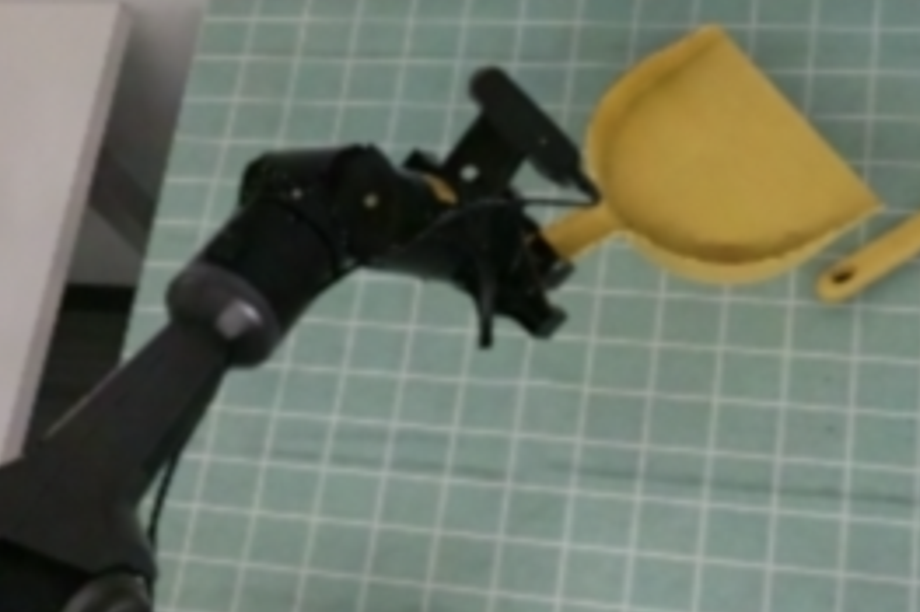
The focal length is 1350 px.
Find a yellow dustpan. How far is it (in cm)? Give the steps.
Position in the image: (690, 169)
Edge pixels: (602, 99), (768, 279)
Span in pixels = √((768 − 602)² + (279 − 99)²) = 245 px
Real span ≈ 17.1 cm
Depth = focal length × real span / span in pixels = 1350 × 17.1 / 245 = 94.2 cm
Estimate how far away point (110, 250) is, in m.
1.774
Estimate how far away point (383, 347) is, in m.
1.036
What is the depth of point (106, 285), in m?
1.895
